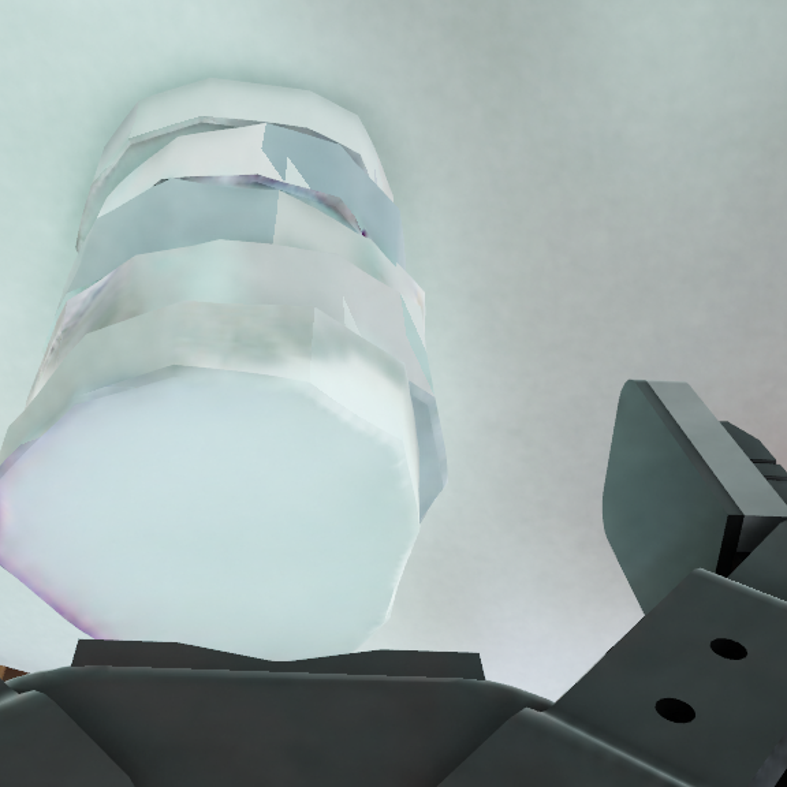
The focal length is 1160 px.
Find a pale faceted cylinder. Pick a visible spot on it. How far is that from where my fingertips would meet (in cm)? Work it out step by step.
Where the fingertips would meet: at (280, 415), depth ≈ 15.3 cm
Pale faceted cylinder: at (339, 185), depth ≈ 25.1 cm
Forward = object depth − fingertip depth = 25.1 − 15.3 = 9.8 cm
Right of the fingertips ≈ 1.1 cm
Down from the fingertips ≈ -4.8 cm
Straight-line distance = √(forward² + right² + down²) = √(9.8² + 1.1² + (-4.8)²) = 11.0 cm
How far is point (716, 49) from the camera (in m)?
0.273
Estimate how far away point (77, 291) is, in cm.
23.2
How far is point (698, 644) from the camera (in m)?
0.080
